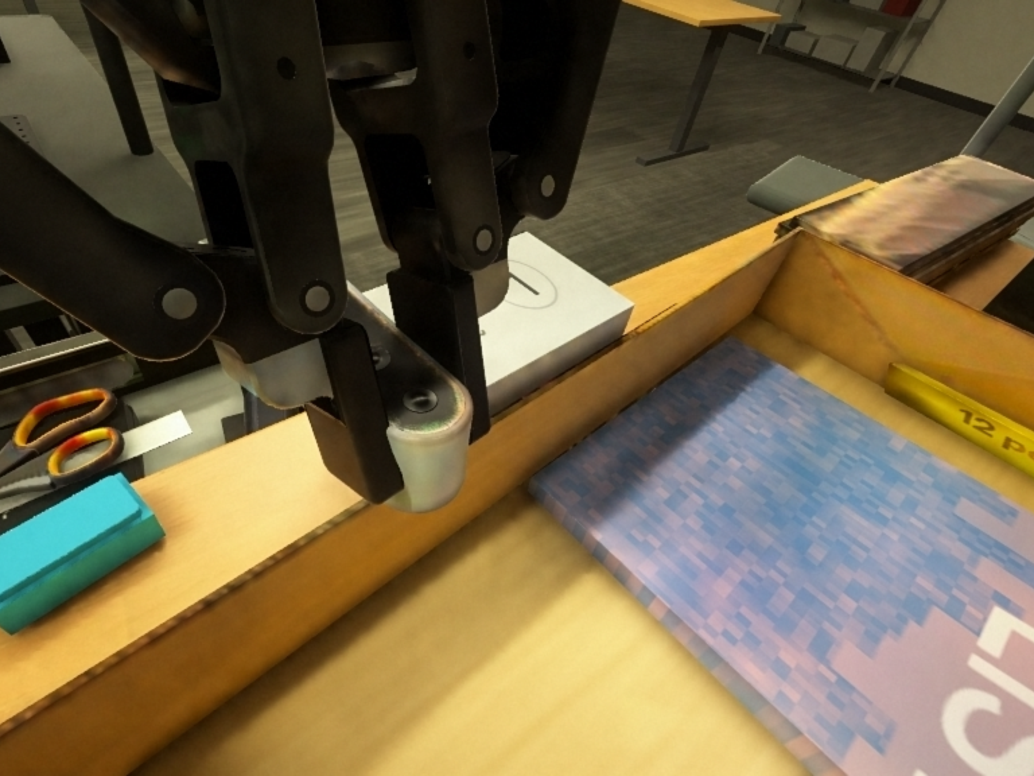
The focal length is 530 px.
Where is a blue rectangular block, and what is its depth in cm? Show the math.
Pixel: (23, 575)
Endpoints: (37, 515), (84, 588)
Size in pixels = √((84 - 37)² + (588 - 515)²) = 87 px
Actual size ≈ 3.7 cm
Distance from the camera = focal length · actual size / size in pixels = 530 · 3.7 / 87 = 22.5 cm
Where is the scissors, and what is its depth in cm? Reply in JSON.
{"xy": [8, 473], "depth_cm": 38.2}
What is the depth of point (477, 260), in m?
0.099
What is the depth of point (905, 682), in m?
0.223
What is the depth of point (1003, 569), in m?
0.267
